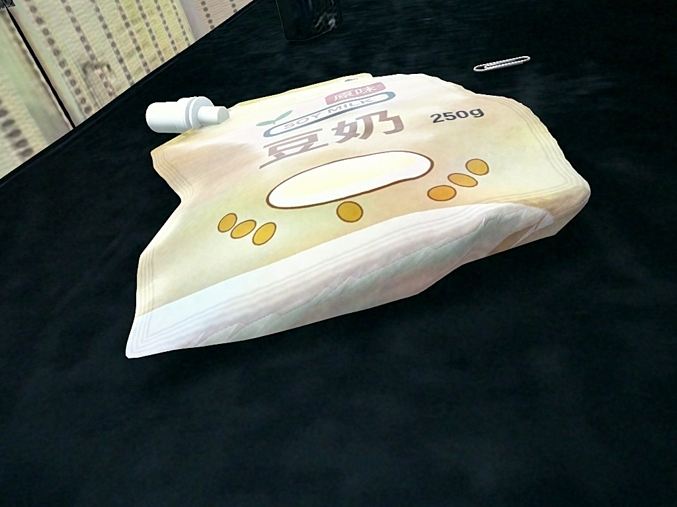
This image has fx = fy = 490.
**Question:** Depth reading at the pale yellow spout pouch at (x=342, y=202)?
**Answer:** 12.6 cm

**Question:** Camera-to-spot at pixel (x=2, y=230) range?
**Answer:** 21.5 cm

**Question:** Compare the depth of the spot at pixel (x=592, y=502) and the spot at pixel (x=480, y=129). Which is farther?
**Answer:** the spot at pixel (x=480, y=129)

